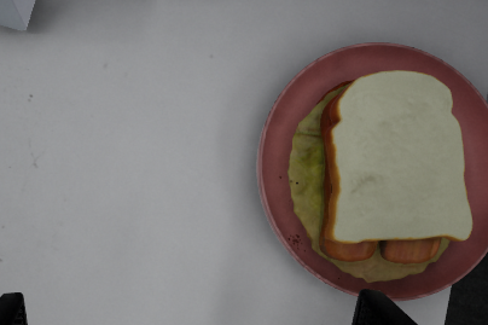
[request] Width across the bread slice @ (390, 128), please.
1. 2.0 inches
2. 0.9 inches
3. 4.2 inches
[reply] 3. 4.2 inches
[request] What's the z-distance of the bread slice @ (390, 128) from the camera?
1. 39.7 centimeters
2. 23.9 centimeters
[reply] 1. 39.7 centimeters
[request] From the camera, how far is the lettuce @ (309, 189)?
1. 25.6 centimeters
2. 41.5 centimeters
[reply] 2. 41.5 centimeters
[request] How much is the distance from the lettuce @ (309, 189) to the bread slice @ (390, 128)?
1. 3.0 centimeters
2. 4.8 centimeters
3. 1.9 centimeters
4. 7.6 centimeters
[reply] 4. 7.6 centimeters
